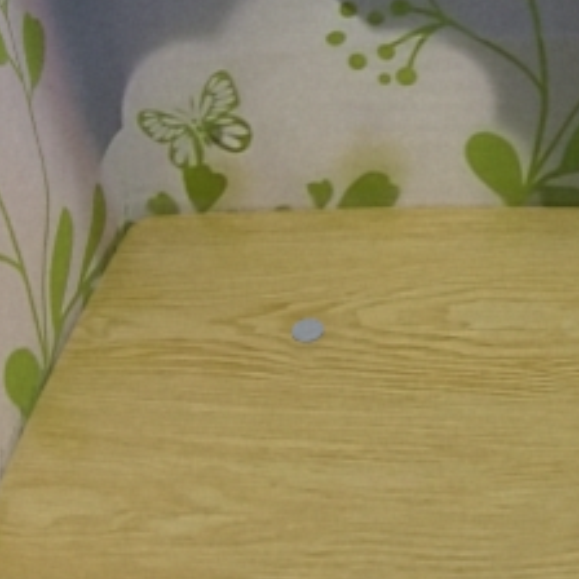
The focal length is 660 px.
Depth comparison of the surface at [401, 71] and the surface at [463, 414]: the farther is the surface at [401, 71].
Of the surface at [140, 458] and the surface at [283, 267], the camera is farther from the surface at [283, 267].
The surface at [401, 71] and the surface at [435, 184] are 0.123 m apart.
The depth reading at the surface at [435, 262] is 0.565 m.
